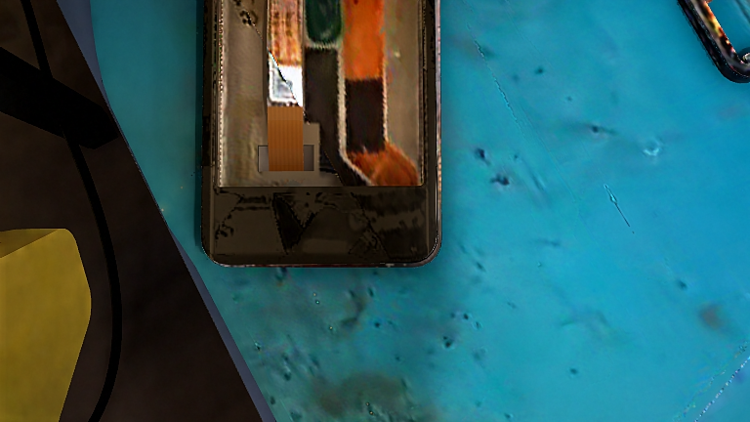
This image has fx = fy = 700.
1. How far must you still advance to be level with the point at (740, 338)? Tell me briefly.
Looks like 8.3 cm.
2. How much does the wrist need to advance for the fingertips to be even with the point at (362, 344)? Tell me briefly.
8.2 cm.
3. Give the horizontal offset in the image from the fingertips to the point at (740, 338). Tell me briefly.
10.3 cm to the right, roughly.
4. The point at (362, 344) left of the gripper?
Yes
